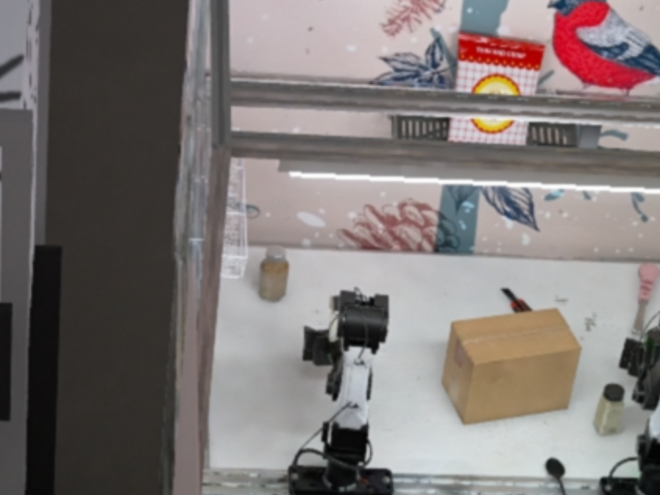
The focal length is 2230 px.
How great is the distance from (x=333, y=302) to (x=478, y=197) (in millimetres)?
619

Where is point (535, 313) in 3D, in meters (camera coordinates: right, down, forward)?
(0.416, 0.132, 4.499)

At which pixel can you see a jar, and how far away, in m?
[275,283], 4.686 m

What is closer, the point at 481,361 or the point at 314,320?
the point at 481,361

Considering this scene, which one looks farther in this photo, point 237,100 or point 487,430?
point 487,430

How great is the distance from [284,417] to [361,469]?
0.721ft

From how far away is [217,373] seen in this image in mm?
4504

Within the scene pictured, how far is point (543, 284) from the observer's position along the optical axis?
4.845 meters

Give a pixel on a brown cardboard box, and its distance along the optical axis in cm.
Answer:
(479, 386), 439.7 cm

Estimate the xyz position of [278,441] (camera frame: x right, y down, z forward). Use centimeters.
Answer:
(-10.0, 37.8, 436.2)

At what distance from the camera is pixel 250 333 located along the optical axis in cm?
461.6

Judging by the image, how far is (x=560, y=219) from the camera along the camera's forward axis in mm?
4917

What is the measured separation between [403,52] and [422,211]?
405 mm

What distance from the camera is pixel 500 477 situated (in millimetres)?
4346

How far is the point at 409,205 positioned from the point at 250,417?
71.0 centimetres

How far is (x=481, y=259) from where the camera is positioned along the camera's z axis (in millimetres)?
4894

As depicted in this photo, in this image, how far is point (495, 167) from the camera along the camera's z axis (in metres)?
3.462

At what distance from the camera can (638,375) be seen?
4385mm

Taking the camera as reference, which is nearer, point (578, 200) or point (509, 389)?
point (509, 389)
